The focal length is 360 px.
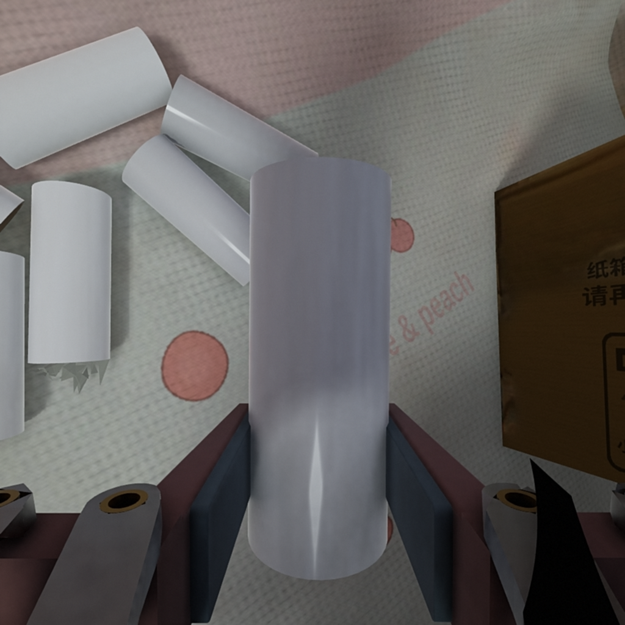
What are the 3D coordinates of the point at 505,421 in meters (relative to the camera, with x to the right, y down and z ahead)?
(0.189, 0.107, 0.355)

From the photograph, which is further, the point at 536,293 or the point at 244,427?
the point at 536,293

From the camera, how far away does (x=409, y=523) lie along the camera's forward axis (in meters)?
0.07

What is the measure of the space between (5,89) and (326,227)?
21.1 centimetres

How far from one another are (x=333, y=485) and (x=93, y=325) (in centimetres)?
18.2

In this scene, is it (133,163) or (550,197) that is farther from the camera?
(550,197)

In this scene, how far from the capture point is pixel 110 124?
21.8 cm

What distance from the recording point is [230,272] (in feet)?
0.82

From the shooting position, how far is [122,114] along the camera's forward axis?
8.50 inches

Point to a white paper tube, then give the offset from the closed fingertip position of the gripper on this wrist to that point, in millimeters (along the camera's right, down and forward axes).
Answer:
[308, 375], offset (-2, -25, -31)

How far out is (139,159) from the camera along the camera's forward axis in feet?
0.71

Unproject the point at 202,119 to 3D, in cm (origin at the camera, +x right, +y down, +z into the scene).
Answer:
(-6.9, -12.1, 22.8)

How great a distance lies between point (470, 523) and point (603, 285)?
298mm

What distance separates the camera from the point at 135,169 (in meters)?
0.22

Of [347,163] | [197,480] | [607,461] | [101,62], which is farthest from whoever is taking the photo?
[607,461]

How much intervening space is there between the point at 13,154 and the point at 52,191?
26 millimetres

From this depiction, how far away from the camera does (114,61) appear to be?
0.657ft

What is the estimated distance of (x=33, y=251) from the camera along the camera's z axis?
20.2cm
